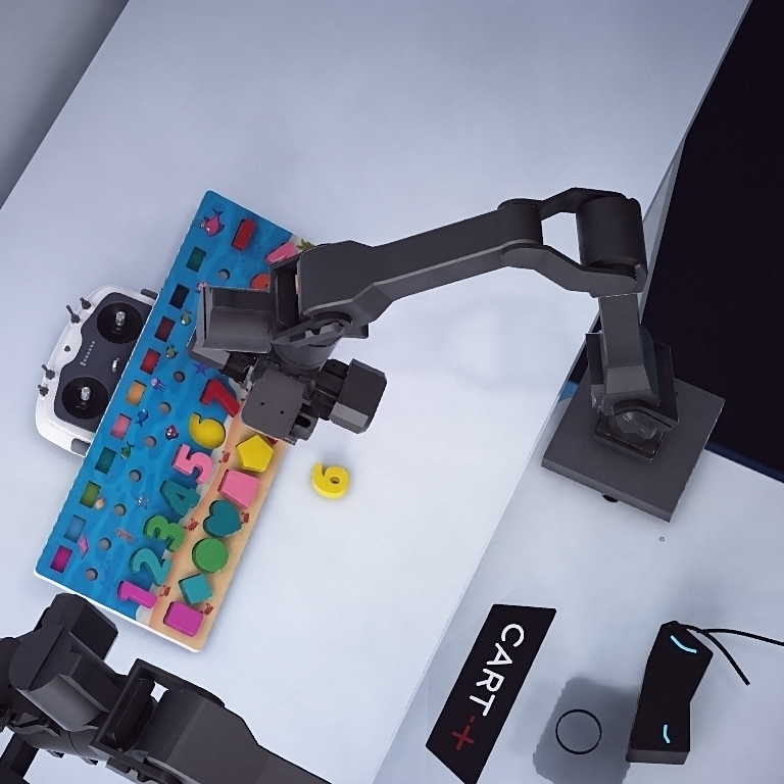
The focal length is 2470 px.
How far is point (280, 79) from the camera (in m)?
2.624
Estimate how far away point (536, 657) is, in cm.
239.3
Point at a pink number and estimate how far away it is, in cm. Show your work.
Pixel: (189, 464)
Endpoints: (176, 456), (211, 473)
Apparent size = √((211 - 176)² + (473 - 456)²) = 39 px
Actual size ≈ 3.7 cm
Depth = focal length · actual size / apparent size = 2470 · 3.7 / 39 = 234.3 cm
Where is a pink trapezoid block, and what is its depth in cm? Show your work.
Pixel: (231, 488)
Endpoints: (222, 481), (254, 495)
Apparent size = √((254 - 222)² + (495 - 481)²) = 35 px
Actual size ≈ 3.4 cm
Depth = focal length · actual size / apparent size = 2470 · 3.4 / 35 = 239.9 cm
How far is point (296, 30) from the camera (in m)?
2.652
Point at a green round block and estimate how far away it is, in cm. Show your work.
Pixel: (210, 554)
Endpoints: (197, 568), (223, 543)
Apparent size = √((223 - 197)² + (568 - 543)²) = 36 px
Actual size ≈ 3.5 cm
Depth = focal length · actual size / apparent size = 2470 · 3.5 / 36 = 240.1 cm
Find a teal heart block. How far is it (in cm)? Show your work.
Pixel: (230, 520)
Endpoints: (205, 530), (235, 510)
Apparent size = √((235 - 205)² + (530 - 510)²) = 36 px
Actual size ≈ 3.6 cm
Depth = focal length · actual size / apparent size = 2470 · 3.6 / 36 = 247.0 cm
